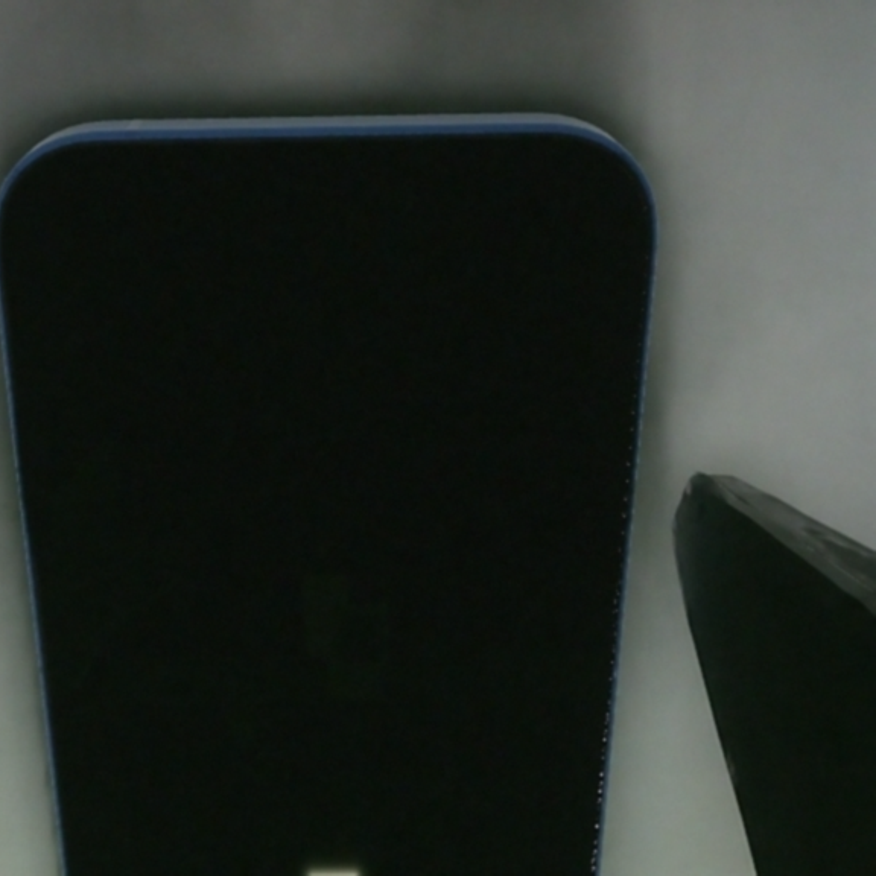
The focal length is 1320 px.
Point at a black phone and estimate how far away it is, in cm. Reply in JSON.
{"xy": [367, 631], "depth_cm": 15.8}
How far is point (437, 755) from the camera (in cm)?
16.5
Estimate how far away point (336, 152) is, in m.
0.136
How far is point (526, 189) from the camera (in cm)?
13.7
